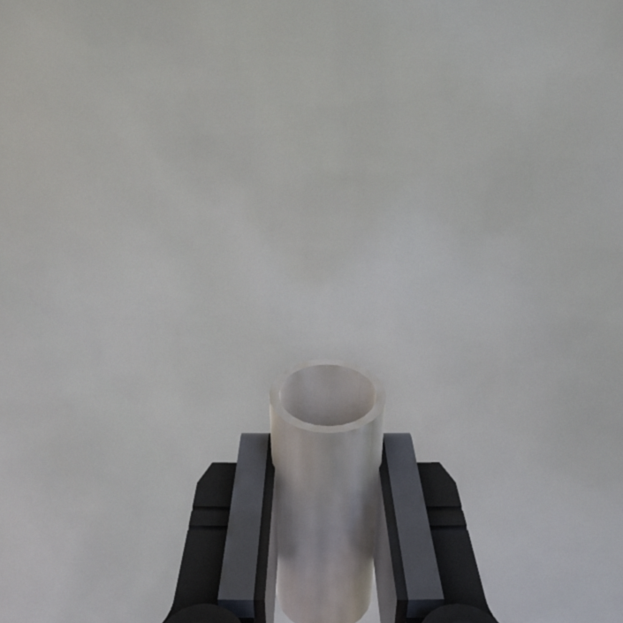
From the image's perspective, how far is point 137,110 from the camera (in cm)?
15.7

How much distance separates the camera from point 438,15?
148 millimetres

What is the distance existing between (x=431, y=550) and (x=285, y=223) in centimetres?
8.9

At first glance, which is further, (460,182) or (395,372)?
(395,372)

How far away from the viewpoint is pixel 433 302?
0.186m

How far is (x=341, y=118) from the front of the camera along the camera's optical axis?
0.159 m

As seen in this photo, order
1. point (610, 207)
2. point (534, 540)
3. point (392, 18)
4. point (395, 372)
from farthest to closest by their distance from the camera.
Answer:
point (534, 540), point (395, 372), point (610, 207), point (392, 18)

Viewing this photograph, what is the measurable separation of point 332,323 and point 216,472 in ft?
0.228

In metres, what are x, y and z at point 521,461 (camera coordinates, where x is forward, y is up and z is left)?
(0.217, -0.045, -0.063)

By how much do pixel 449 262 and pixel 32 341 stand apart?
10.9cm

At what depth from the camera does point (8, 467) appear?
21.2 cm

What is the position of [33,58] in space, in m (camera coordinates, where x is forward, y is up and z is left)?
(0.150, 0.053, 0.058)

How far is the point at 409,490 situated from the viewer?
0.389 ft

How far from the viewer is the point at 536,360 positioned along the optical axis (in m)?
0.197

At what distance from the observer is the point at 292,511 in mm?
123

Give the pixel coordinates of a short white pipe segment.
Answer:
[304,406]

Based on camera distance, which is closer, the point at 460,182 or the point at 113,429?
the point at 460,182
